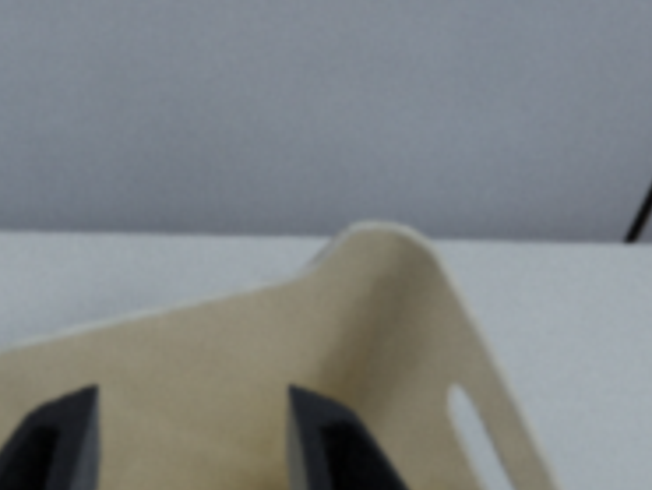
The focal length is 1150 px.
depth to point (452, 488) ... 25.2cm.
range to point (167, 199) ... 36.8cm.
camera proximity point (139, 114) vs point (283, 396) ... Point (283, 396).
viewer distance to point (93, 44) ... 30.9cm.
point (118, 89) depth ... 32.4cm.
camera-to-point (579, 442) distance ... 34.6cm.
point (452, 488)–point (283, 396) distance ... 4.8cm.
